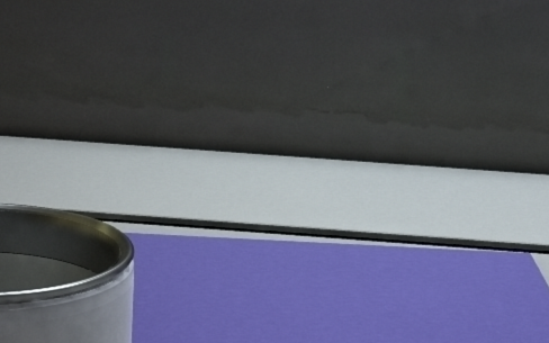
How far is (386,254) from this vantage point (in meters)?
0.77

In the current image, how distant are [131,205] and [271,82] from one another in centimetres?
16.1

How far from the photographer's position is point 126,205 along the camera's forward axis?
2.767ft

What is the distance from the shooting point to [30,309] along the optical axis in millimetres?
407

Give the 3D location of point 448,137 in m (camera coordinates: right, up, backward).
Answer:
(0.108, 0.021, -0.966)

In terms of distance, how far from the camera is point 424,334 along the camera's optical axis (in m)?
0.66

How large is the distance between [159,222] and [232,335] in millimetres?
189

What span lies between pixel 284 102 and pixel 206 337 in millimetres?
344

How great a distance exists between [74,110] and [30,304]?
580 millimetres

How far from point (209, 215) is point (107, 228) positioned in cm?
36.8

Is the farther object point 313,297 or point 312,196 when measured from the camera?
point 312,196

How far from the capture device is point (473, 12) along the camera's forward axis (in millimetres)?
946

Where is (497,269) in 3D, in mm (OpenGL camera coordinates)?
(108, -48, -756)

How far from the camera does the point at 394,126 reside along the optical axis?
96.7 cm

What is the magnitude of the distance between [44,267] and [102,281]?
0.07 meters

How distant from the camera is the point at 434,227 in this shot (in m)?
0.83

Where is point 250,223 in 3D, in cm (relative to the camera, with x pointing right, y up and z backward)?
(-1.3, -2.7, -82.4)

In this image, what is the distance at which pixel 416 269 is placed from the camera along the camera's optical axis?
749 millimetres

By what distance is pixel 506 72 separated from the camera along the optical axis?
95.4cm
